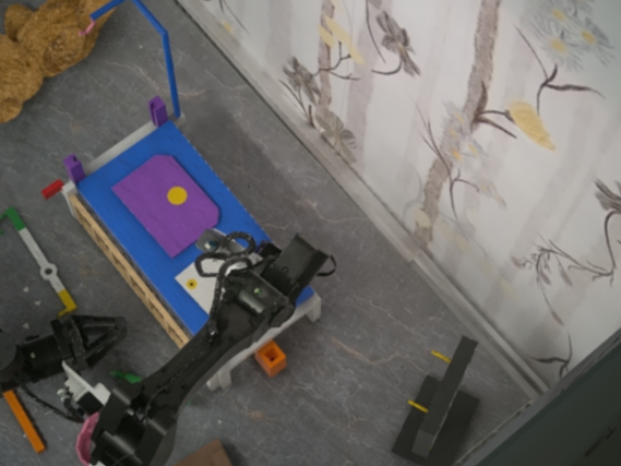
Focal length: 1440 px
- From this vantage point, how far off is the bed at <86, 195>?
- 7.3 feet
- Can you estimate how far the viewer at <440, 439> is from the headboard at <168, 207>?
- 1.8 feet
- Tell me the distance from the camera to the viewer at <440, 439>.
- 7.2 feet
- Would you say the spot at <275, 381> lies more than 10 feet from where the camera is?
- no
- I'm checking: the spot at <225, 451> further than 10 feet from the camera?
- no
